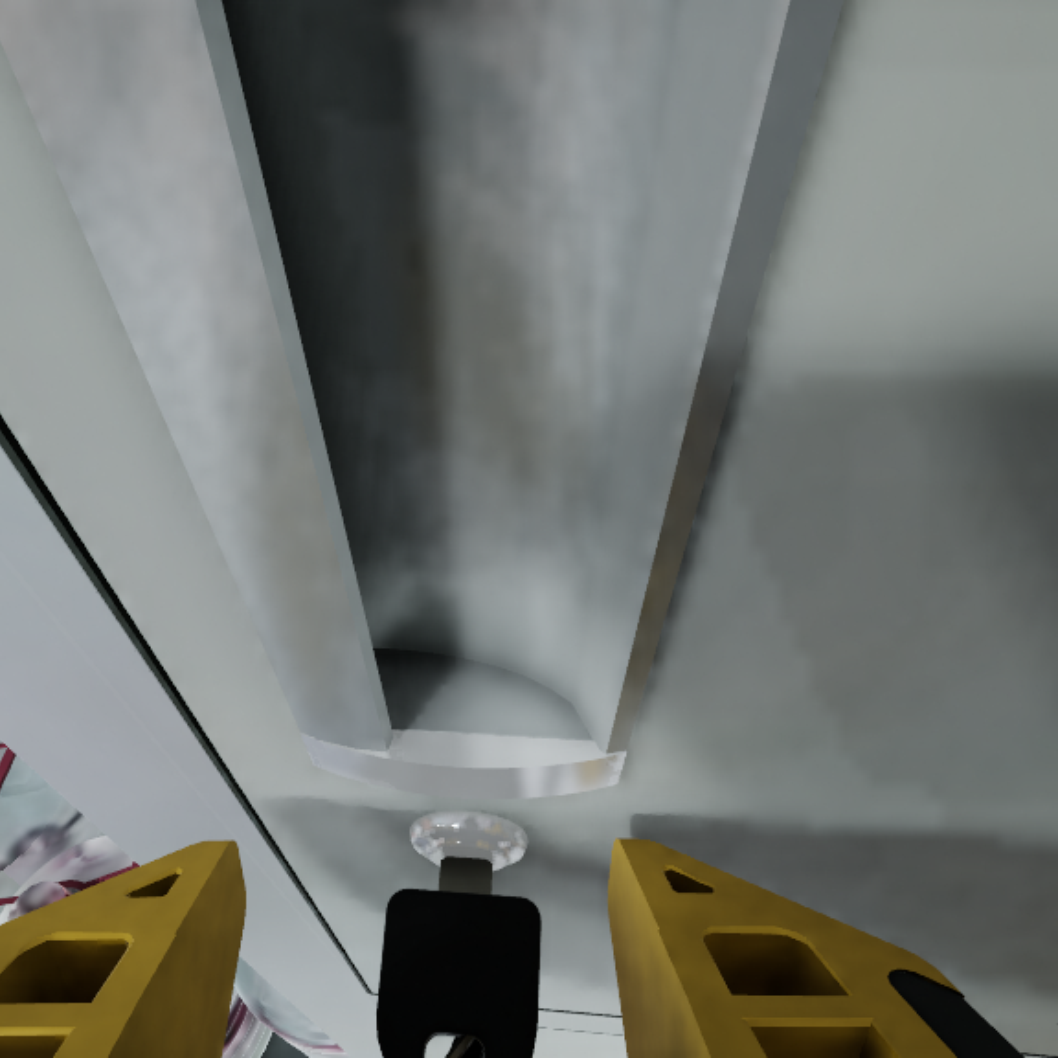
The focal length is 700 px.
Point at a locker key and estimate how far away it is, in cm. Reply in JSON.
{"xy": [478, 957], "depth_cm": 9.9}
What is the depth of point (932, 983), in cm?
6.6
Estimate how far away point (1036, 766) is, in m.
0.082
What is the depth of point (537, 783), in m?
0.089
